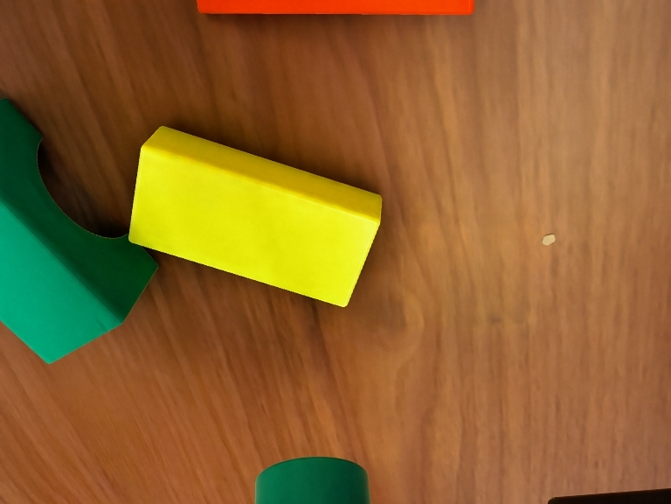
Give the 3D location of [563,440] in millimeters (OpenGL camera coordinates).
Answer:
(76, -62, -205)

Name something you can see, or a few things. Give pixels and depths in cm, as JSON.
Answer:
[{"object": "yellow rectangular block", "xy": [306, 237], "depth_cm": 15.6}]

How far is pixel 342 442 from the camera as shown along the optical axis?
0.707ft

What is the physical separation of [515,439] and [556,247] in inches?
2.95

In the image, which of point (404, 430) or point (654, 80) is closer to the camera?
point (654, 80)

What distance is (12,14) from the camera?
5.86 inches

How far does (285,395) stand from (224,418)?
25 millimetres

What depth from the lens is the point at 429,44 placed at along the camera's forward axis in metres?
0.14

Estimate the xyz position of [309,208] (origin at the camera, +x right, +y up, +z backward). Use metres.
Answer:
(-0.006, 0.011, -0.151)

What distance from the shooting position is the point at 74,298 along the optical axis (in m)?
0.15

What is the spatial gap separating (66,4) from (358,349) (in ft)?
0.40

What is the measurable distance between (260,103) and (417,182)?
0.04m

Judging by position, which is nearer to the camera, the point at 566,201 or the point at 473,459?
the point at 566,201

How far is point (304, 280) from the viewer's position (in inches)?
6.40

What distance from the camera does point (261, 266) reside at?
162 mm

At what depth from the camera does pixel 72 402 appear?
0.715 ft

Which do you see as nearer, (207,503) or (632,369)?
(632,369)

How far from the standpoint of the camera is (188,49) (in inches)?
5.88
